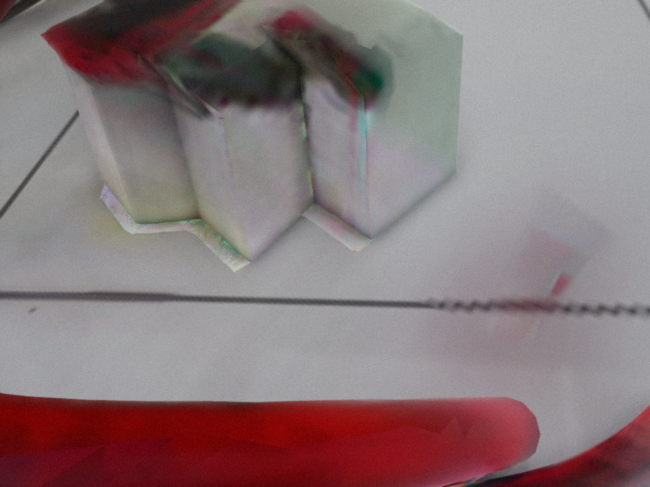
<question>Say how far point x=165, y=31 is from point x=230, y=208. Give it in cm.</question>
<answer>8.7 cm</answer>
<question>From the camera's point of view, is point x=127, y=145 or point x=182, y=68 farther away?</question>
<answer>Point x=127, y=145</answer>
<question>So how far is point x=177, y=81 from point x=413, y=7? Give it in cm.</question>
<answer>11.4 cm</answer>
